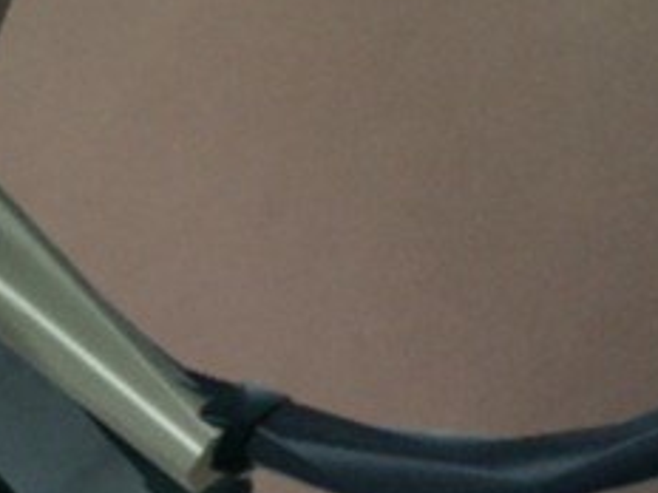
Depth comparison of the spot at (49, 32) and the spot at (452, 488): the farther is the spot at (49, 32).
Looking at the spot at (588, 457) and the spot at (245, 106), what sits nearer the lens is the spot at (588, 457).
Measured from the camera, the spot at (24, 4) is 760 millimetres away.
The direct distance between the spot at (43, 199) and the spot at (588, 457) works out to 477 millimetres.
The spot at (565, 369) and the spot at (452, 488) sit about 436 millimetres from each other.
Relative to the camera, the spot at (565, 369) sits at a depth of 707 millimetres.
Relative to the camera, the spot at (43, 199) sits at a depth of 741 millimetres.
